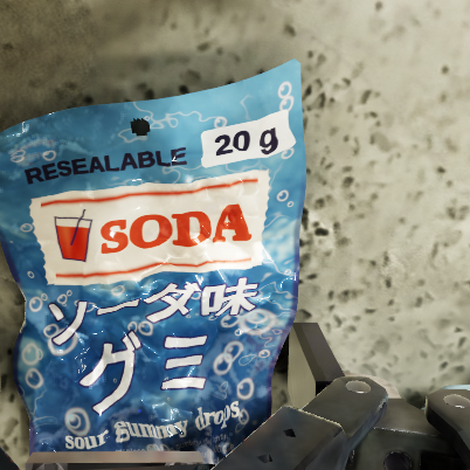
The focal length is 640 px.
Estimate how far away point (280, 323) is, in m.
0.166
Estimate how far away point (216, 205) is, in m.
0.165
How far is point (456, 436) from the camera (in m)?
0.118
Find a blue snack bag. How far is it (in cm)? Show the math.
Position in the image: (139, 312)
Opposite edges: (25, 308), (299, 252)
Span in the image = √((299 - 25)² + (308 - 252)²) = 280 px
True span ≈ 7.4 cm
Distance from the camera = focal length · true span / span in the image = 640 · 7.4 / 280 = 16.9 cm
